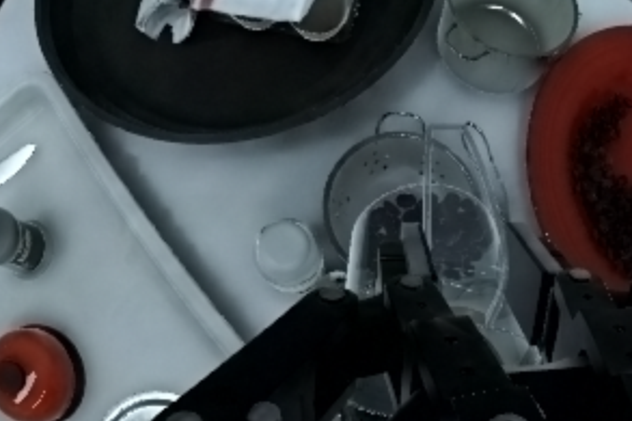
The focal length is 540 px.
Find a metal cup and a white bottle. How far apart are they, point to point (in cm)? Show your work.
Metal cup: at (505, 16), depth ≈ 42.6 cm
White bottle: at (292, 273), depth ≈ 28.5 cm
Difference in the image plane ≈ 23.6 cm
Depth difference = 42.6 - 28.5 = 14.1 cm
Distance = √(difference in the image plane² + depth difference²) = √(23.6² + 14.1²) = 27.5 cm
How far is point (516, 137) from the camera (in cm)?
38.8
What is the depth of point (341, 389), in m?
0.113
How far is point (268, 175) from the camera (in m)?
0.373
